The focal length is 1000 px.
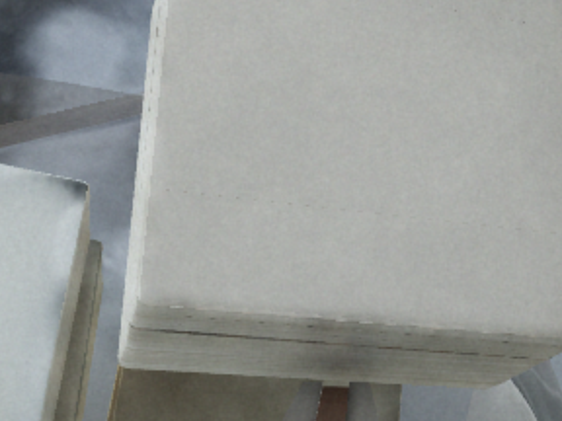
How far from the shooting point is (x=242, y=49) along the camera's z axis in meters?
0.169

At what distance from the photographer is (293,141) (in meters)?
0.165

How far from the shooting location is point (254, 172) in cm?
16.2

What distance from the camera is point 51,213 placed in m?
0.215

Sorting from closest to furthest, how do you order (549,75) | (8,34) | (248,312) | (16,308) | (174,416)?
(248,312) < (549,75) < (16,308) < (174,416) < (8,34)

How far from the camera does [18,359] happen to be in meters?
0.205

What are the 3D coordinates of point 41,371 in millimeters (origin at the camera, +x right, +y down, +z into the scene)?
(-47, 32, 205)

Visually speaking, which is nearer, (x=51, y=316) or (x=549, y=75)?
(x=549, y=75)

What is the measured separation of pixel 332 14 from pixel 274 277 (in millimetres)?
50

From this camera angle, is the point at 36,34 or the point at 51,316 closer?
the point at 51,316

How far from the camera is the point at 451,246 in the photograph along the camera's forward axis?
165 millimetres

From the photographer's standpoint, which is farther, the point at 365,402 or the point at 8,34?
the point at 8,34

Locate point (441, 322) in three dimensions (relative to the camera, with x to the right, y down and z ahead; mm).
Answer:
(26, 18, 160)

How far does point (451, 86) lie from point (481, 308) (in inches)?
1.61

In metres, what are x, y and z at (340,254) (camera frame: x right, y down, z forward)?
(0.010, 0.007, 0.160)

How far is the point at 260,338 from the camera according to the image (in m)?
0.169

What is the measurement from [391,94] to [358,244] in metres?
0.029

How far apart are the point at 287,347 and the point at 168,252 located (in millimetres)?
32

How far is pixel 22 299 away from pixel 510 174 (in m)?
0.102

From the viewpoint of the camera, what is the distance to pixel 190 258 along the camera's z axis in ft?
0.508

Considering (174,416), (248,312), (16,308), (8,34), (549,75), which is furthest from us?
(8,34)

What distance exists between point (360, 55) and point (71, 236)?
3.05 inches

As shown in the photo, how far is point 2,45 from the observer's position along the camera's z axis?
1.160ft
